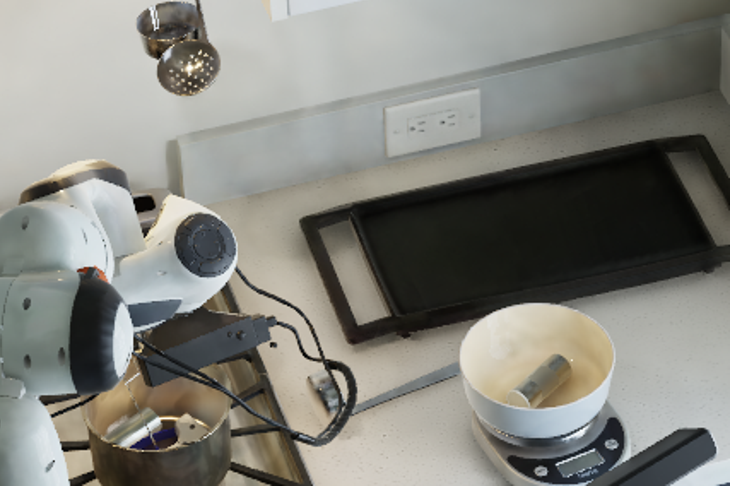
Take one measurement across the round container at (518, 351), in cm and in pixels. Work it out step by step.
True size ≈ 17.4 cm
Edge pixels: (459, 370), (613, 370)
Size in the image = 613 − 459 = 154 px
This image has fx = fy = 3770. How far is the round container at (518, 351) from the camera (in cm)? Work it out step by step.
Depth = focal length × true size ÷ size in the image = 3770 × 17.4 ÷ 154 = 426.0 cm
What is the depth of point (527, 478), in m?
4.247
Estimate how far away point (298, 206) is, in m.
4.680
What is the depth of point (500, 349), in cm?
436.6
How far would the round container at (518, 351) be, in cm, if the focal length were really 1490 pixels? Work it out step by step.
Depth = focal length × true size ÷ size in the image = 1490 × 17.4 ÷ 154 = 168.4 cm
